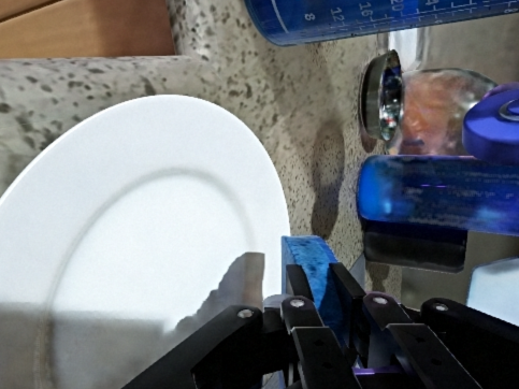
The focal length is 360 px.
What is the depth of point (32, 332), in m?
0.129
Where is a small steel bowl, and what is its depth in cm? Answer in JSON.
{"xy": [385, 97], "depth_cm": 51.2}
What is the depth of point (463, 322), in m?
0.110
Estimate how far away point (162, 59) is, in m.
0.189
